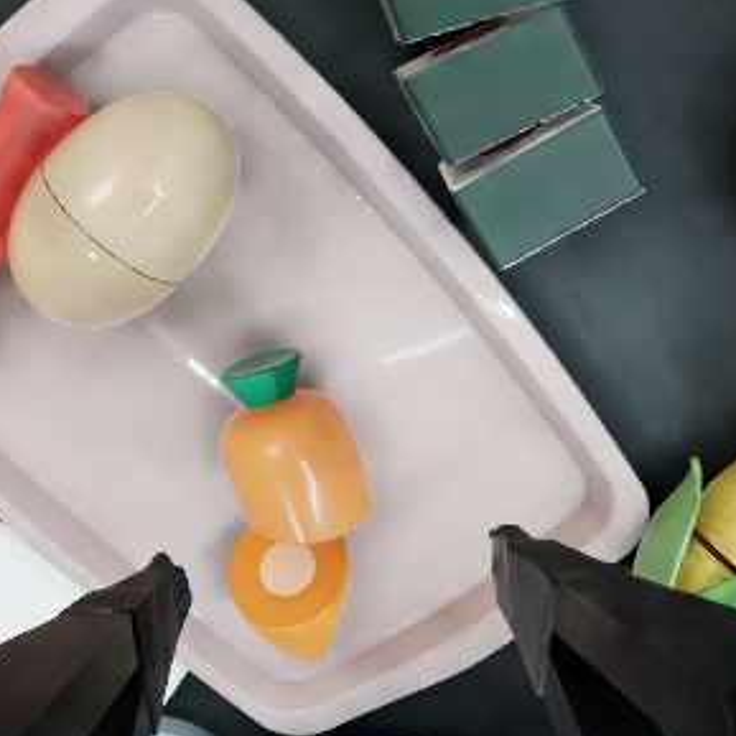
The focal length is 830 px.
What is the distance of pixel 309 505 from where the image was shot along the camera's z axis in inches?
7.65

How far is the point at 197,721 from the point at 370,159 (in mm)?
206

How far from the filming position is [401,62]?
0.190 meters

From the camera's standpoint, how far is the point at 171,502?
0.770ft

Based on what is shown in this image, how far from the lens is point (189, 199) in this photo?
16.4 cm

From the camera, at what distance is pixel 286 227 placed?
20.4cm

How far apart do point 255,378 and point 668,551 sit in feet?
0.394

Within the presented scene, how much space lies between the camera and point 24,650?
9.5 cm

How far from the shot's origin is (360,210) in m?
0.203

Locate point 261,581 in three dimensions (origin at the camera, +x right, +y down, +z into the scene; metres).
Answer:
(-0.030, 0.059, 0.221)

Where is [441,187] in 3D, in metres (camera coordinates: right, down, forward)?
(0.018, -0.045, 0.203)

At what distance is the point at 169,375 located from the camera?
0.217 m

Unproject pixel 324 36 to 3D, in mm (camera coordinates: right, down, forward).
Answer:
(-9, -79, 188)

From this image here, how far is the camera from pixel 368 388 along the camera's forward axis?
0.221 m
